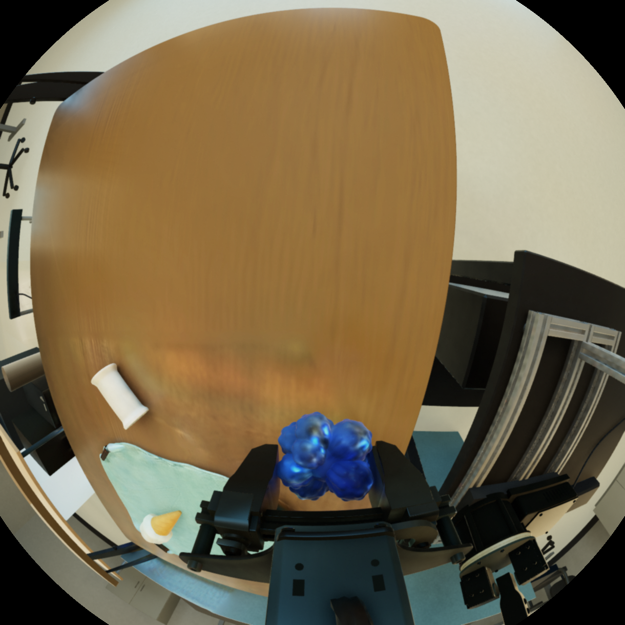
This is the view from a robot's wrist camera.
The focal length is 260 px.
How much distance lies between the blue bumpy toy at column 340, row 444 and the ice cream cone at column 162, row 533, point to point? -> around 30.5 centimetres
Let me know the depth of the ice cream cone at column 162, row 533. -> around 19.1 centimetres
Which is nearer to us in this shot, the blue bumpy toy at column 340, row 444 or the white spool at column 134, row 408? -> the blue bumpy toy
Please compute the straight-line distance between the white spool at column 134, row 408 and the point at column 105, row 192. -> around 18.0 centimetres
